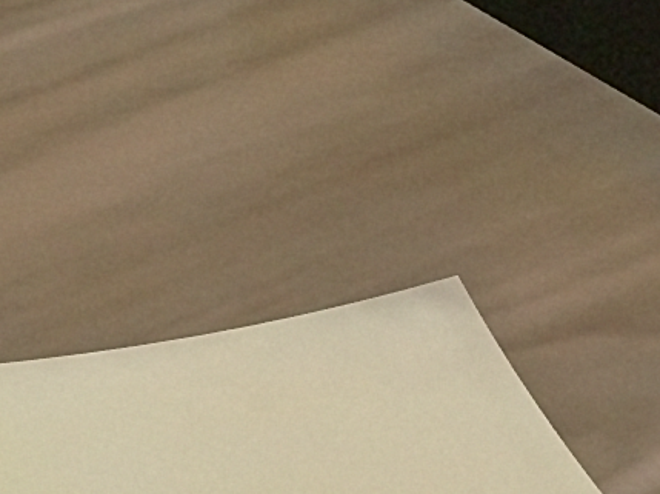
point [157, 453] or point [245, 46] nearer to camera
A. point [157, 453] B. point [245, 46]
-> A. point [157, 453]
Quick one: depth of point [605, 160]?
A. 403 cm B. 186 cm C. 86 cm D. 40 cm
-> D. 40 cm
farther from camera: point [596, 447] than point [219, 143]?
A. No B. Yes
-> A. No
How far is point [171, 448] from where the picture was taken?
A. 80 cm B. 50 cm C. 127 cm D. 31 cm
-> D. 31 cm
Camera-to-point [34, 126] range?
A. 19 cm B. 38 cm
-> B. 38 cm
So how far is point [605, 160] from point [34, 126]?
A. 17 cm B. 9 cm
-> B. 9 cm
